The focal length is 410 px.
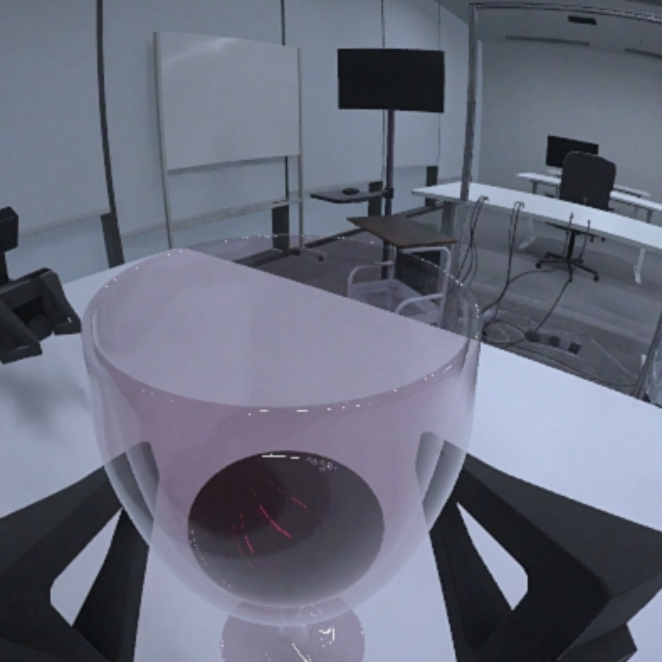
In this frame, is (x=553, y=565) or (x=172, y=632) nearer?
(x=553, y=565)

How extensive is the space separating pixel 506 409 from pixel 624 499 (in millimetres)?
182

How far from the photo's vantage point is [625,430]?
0.404 meters

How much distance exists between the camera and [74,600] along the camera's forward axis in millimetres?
217

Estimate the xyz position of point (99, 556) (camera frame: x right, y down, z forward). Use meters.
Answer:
(-0.184, 0.188, 0.257)

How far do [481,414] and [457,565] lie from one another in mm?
387

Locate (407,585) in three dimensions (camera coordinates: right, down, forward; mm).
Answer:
(62, 192, 262)

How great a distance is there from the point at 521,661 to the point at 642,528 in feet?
0.107

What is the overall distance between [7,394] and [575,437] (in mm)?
726

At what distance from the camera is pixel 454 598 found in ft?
0.275

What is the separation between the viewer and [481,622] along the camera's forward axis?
78 millimetres

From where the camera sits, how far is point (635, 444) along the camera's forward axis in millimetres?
381

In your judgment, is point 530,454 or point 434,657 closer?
point 434,657

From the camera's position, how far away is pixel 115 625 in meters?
0.070

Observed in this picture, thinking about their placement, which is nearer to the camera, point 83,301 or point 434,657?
point 434,657

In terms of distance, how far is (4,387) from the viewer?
43.8 cm

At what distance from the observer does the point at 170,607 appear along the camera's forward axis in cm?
23.2
